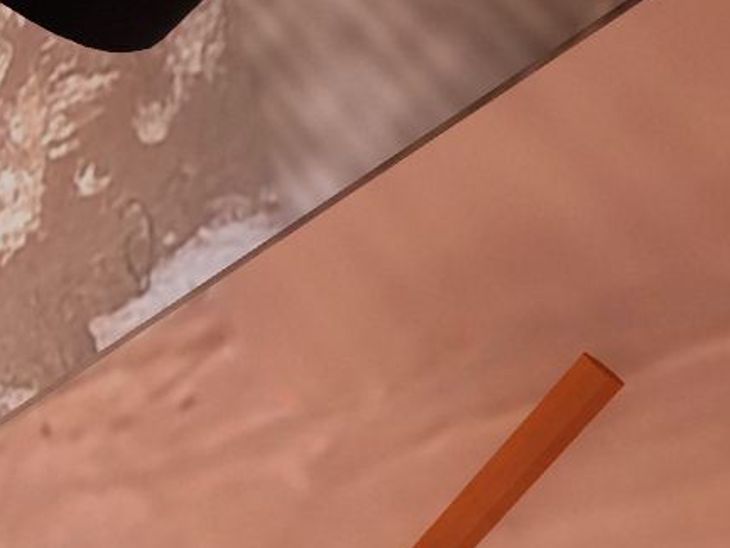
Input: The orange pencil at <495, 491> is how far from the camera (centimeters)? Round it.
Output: 17 centimeters
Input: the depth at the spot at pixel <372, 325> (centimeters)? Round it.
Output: 19 centimeters
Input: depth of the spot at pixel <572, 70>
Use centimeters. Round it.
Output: 17 centimeters
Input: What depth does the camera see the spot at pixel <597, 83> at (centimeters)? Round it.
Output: 17 centimeters
